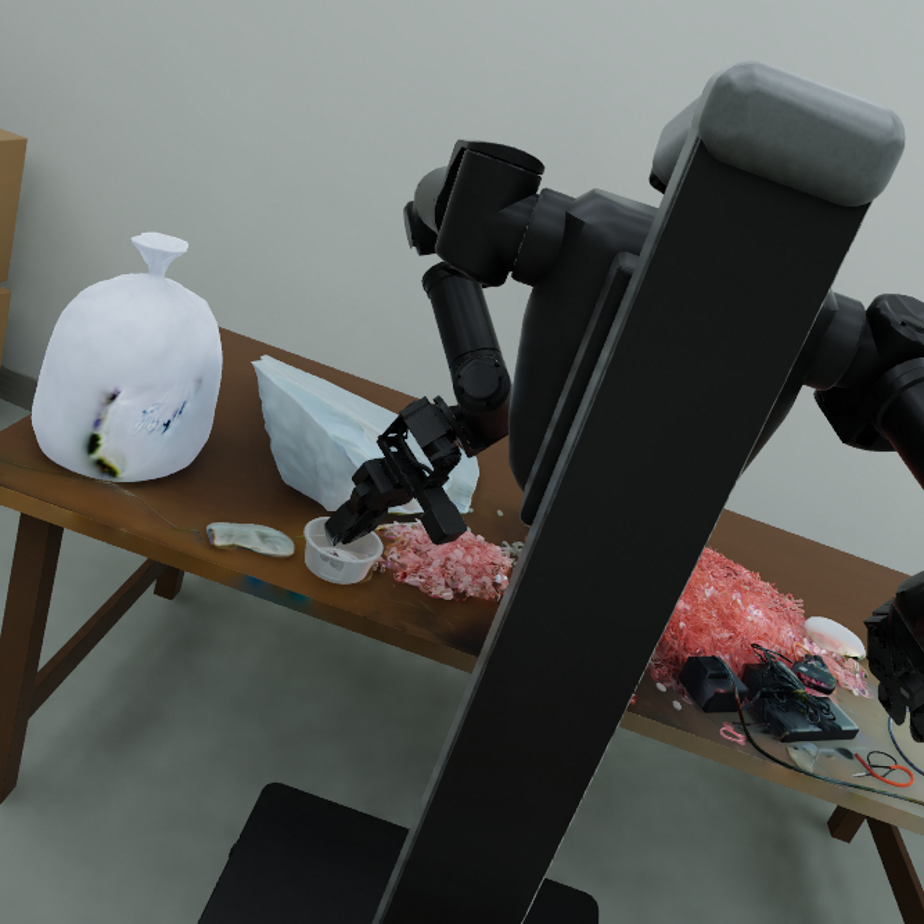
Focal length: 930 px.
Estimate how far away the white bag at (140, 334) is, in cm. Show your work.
Physical span ≈ 38.4 cm
Endpoints: (107, 480), (164, 235)
Span in the image = √((164 − 107)² + (480 − 235)²) = 252 px
Distance from the camera = focal length × physical span ÷ span in the image = 930 × 38.4 ÷ 252 = 141.7 cm
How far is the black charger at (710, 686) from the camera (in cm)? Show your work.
Physical span ≈ 9.8 cm
Endpoints: (688, 658), (730, 711)
Span in the image = √((730 − 688)² + (711 − 658)²) = 68 px
Distance from the camera = focal length × physical span ÷ span in the image = 930 × 9.8 ÷ 68 = 134.0 cm
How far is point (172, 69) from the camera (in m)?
2.498
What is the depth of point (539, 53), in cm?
228.3
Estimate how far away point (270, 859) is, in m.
1.382
